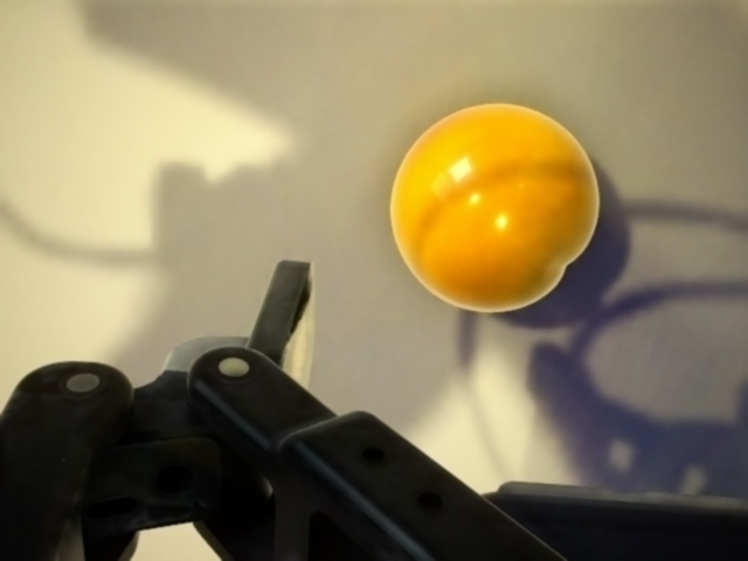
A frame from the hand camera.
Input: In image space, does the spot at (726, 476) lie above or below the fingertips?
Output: Below.
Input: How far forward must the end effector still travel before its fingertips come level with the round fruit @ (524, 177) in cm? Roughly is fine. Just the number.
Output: 6
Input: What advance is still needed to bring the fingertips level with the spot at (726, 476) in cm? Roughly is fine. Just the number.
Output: 10
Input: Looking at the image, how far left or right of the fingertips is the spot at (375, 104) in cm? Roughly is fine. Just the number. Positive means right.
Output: -3
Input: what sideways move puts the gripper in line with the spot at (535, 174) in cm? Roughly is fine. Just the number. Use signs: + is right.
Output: +1
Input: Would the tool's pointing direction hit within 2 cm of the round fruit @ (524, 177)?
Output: Yes.
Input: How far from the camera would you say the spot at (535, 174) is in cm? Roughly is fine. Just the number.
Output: 22
